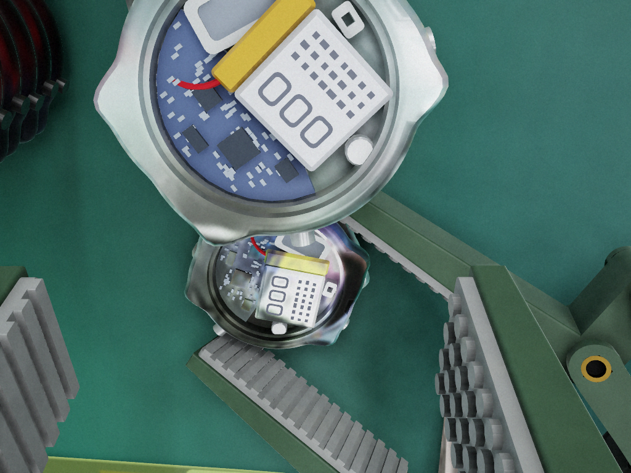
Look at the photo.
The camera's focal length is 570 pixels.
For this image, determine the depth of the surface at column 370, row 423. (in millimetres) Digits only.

197

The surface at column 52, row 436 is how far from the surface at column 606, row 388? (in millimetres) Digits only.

109

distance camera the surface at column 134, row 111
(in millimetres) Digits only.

83

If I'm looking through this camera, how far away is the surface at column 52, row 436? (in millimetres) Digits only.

80

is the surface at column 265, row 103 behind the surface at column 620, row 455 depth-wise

No.

